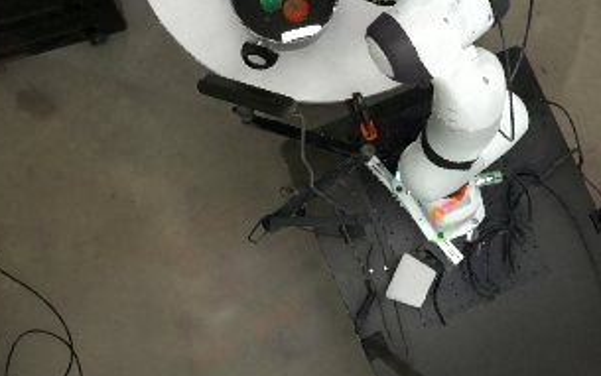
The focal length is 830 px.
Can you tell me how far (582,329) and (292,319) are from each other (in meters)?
1.034

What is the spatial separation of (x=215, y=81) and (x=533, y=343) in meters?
0.904

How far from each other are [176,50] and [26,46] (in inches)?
17.68

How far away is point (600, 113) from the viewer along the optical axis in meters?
2.669

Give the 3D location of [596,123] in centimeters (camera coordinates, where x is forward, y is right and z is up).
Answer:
(266.5, 97.6, 21.4)

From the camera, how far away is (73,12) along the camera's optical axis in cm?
234.8

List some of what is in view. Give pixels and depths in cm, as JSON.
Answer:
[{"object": "black pot", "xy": [267, 46], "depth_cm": 183.2}, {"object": "flat white box", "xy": [416, 280], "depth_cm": 175.7}]

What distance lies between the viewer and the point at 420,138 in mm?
1373

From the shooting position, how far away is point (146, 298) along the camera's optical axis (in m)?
2.592

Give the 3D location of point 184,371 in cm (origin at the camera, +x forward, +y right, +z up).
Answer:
(257.0, -35.4, -56.1)

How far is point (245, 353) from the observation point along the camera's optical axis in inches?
101.47

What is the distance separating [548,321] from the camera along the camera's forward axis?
178.5 cm

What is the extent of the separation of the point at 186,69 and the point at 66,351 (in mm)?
948

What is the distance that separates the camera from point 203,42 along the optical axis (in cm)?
193.2

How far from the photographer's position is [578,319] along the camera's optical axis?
1787 millimetres
